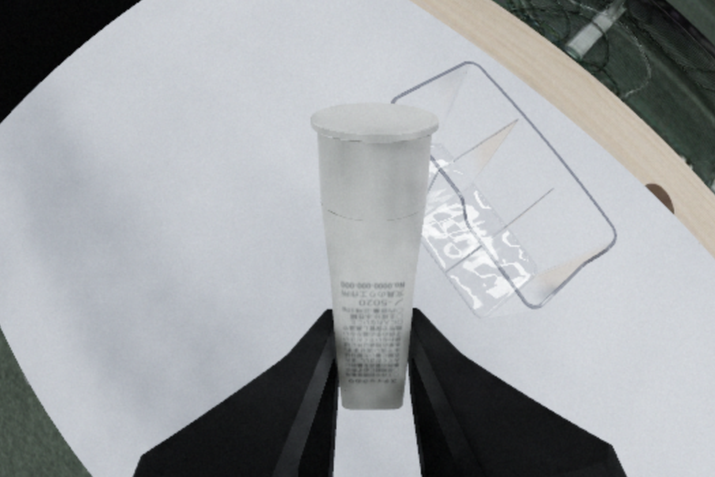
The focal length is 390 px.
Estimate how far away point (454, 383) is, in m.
0.063
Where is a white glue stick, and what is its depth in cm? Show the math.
Location: (368, 367)
Endpoints: (333, 324), (411, 325)
Size in pixels = sqrt((411 - 333)^2 + (325 - 324)^2) = 78 px
Real size ≈ 1.9 cm
Depth = focal length * real size / size in pixels = 390 * 1.9 / 78 = 9.5 cm
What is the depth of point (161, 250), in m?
0.250
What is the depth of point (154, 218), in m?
0.258
